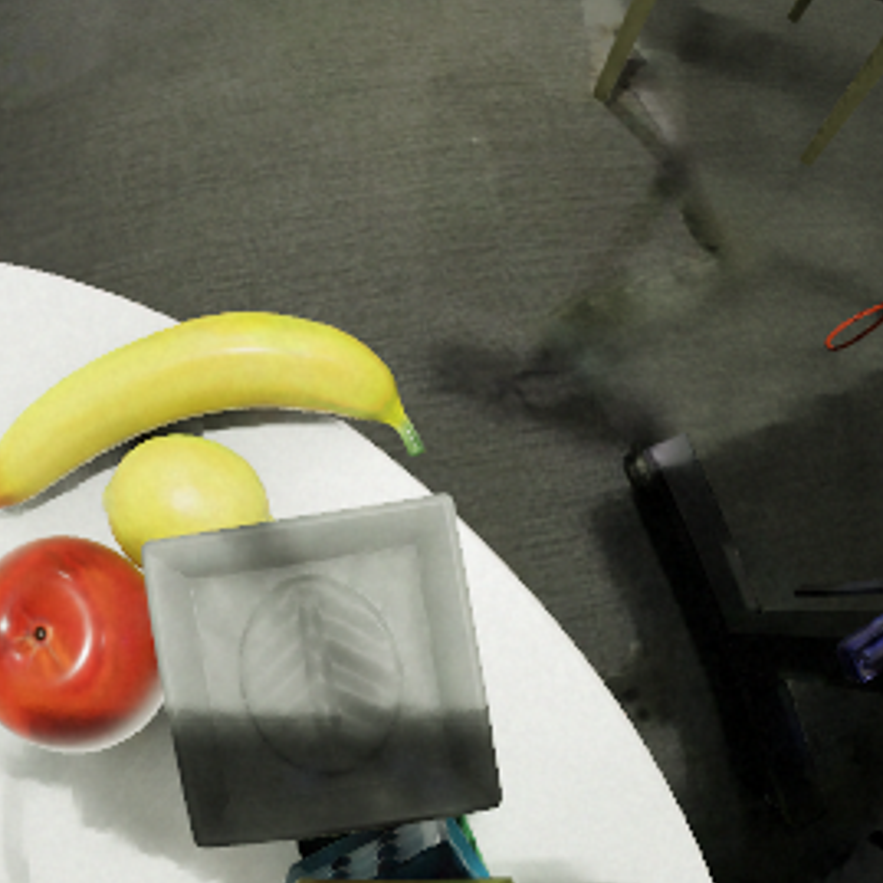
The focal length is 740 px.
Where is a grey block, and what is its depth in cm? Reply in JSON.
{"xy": [346, 645], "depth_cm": 12.1}
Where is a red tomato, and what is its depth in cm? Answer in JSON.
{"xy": [73, 681], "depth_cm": 20.3}
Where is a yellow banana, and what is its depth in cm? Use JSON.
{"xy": [129, 408], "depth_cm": 25.4}
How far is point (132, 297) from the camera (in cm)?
106.9
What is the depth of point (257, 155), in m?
1.105
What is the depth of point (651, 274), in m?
1.086
